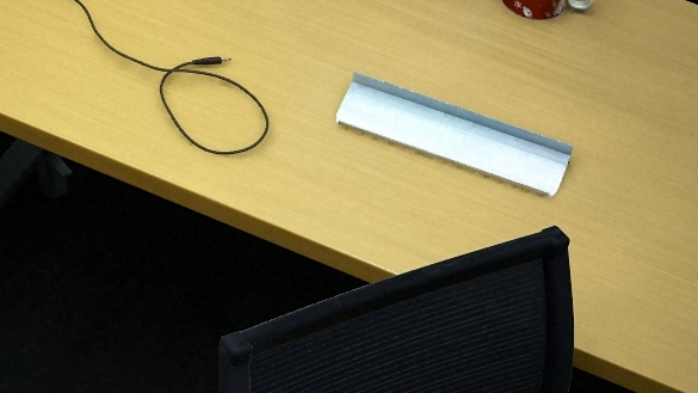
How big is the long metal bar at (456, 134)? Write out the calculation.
True size ≈ 30.2 cm
Edges: (344, 96), (564, 172)
Apparent size = √((564 − 344)² + (172 − 96)²) = 233 px
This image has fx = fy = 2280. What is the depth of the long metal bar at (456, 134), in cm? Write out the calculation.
Distance = focal length × true size ÷ apparent size = 2280 × 30.2 ÷ 233 = 295.5 cm
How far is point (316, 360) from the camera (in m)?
2.436
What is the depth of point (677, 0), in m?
3.295
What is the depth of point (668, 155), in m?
3.015
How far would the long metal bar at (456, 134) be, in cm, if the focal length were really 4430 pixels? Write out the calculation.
Distance = focal length × true size ÷ apparent size = 4430 × 30.2 ÷ 233 = 574.2 cm
